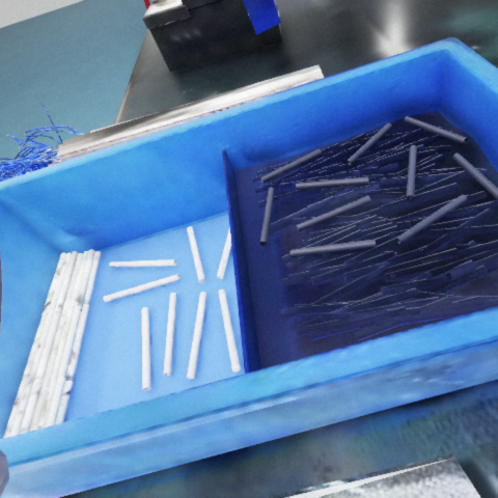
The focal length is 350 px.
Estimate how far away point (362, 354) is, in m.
0.124
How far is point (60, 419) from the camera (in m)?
0.221
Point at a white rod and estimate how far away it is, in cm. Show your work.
Position in the image: (146, 287)
Opposite edges: (103, 299), (180, 276)
Size in the image = √((180 - 103)² + (299 - 276)²) = 80 px
True size ≈ 6.4 cm
Depth = focal length · true size / size in the image = 350 · 6.4 / 80 = 28.0 cm
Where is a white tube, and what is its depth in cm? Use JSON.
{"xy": [145, 348], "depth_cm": 23.9}
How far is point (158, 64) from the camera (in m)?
0.598
